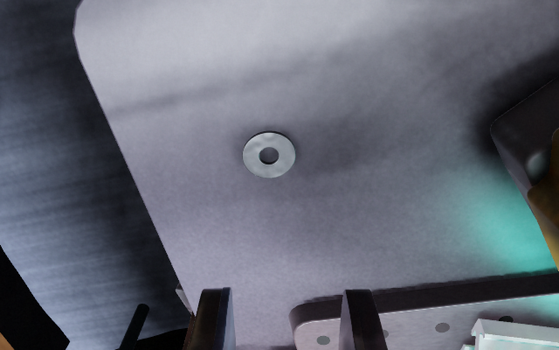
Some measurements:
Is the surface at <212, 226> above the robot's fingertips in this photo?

Yes

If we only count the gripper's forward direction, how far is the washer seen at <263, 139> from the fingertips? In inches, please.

2.5in

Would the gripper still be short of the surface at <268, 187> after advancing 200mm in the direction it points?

No

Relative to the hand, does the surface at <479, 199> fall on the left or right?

Right

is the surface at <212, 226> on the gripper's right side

No

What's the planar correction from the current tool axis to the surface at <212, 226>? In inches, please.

Left: 1.2in, then down: 0.8in

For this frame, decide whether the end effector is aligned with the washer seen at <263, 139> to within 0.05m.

Yes

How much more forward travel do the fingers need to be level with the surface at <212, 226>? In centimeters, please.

6.7cm

